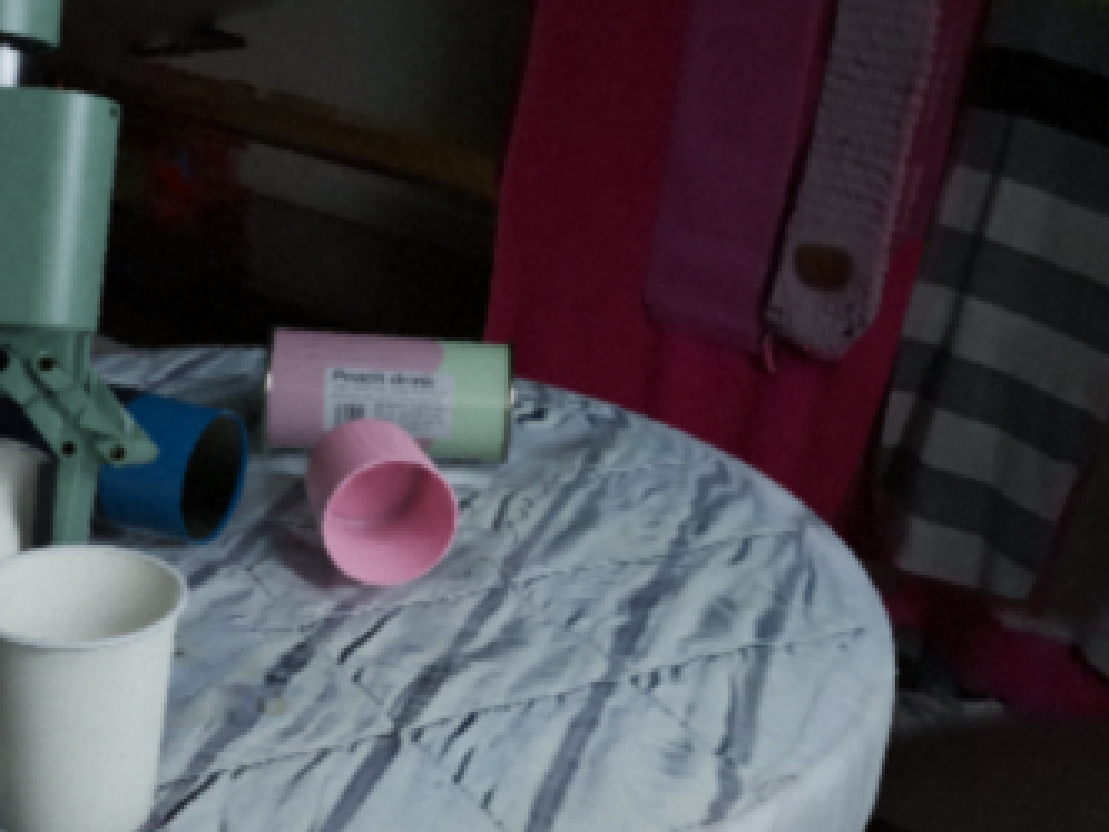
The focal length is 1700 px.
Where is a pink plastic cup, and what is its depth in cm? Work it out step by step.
Position in the image: (375, 476)
Opposite edges: (330, 431), (424, 572)
Apparent span = sqrt((424 - 330)^2 + (572 - 431)^2) = 169 px
True span ≈ 8.0 cm
Depth = focal length * true span / apparent span = 1700 * 8.0 / 169 = 80.5 cm
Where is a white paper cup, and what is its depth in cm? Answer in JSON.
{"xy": [58, 743], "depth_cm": 55.0}
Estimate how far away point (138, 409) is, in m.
0.775
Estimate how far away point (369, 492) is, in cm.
82.5
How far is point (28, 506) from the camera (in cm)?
68.9
